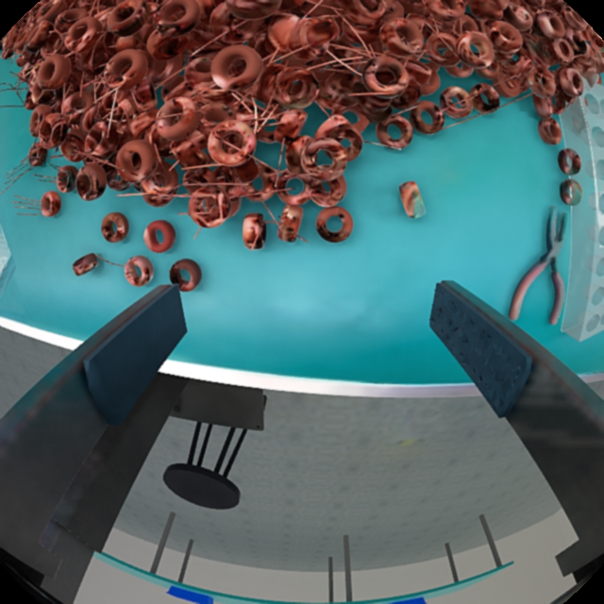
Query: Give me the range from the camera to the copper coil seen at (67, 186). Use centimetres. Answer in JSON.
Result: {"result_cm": 17.2}
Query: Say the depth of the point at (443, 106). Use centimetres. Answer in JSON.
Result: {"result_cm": 15.1}
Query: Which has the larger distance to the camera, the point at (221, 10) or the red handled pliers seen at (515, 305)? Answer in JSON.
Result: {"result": "red handled pliers seen at (515, 305)"}
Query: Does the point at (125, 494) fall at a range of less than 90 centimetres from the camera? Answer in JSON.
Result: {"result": true}
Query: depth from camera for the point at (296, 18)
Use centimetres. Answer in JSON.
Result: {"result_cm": 8.8}
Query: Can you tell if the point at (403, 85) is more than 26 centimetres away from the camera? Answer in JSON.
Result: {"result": false}
